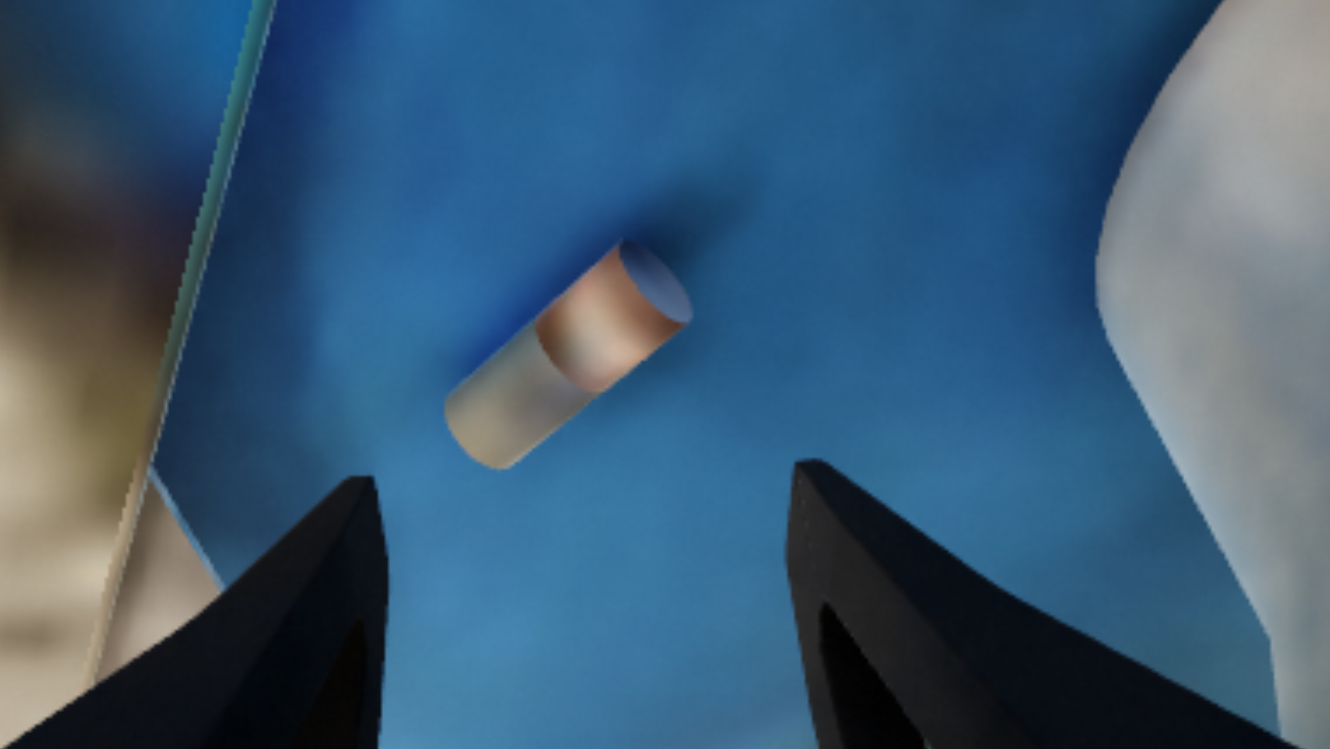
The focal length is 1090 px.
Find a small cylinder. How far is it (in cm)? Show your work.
Pixel: (551, 348)
Edges: (459, 440), (670, 269)
Span in pixels = √((670 - 459)² + (440 - 269)²) = 272 px
Actual span ≈ 3.8 cm
Depth = focal length × actual span / span in pixels = 1090 × 3.8 / 272 = 15.2 cm
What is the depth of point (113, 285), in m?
0.11
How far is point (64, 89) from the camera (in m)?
0.09
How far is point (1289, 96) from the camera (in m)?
0.12
